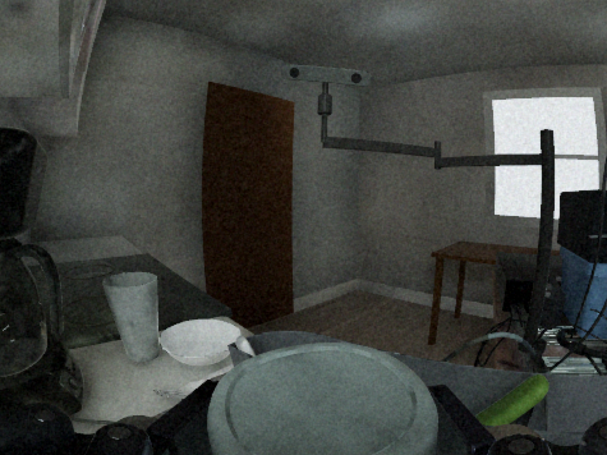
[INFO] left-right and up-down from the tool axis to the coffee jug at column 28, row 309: 34.9 centimeters to the left, 2.7 centimeters down
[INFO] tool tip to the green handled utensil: 11.1 centimeters
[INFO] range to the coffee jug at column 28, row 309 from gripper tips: 36.8 centimeters
